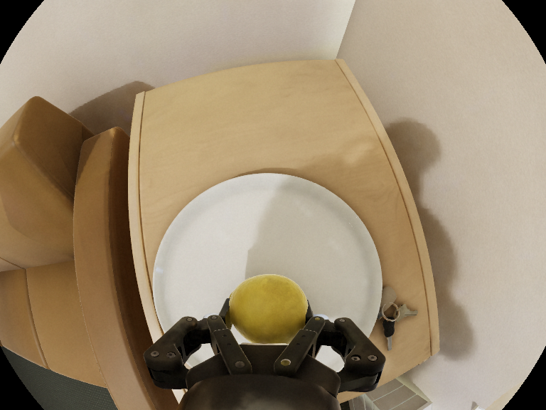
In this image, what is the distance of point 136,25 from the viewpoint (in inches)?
10.48

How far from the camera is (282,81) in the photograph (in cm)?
30.5

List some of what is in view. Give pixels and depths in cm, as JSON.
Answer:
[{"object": "keys", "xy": [403, 311], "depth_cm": 21.6}]

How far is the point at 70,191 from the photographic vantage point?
0.912ft

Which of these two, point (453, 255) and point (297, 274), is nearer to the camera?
point (297, 274)

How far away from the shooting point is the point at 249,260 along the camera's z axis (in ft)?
0.738

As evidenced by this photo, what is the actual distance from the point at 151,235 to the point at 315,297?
0.697 ft

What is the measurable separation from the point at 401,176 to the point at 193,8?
20.15 inches

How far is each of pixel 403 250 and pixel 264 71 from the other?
35.2cm

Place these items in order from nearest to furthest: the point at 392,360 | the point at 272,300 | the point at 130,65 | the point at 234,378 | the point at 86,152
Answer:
the point at 234,378, the point at 272,300, the point at 392,360, the point at 86,152, the point at 130,65

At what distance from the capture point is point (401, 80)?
1.031 ft

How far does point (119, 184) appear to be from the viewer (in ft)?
1.065

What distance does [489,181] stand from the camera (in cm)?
19.0

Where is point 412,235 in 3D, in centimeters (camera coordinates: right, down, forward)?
(19.7, 4.4, 25.2)

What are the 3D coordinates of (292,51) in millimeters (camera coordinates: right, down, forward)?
(53, -417, 471)

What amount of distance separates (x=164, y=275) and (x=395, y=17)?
1.875 ft

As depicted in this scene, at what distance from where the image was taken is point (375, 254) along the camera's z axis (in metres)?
0.223

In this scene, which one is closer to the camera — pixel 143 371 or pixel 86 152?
pixel 143 371
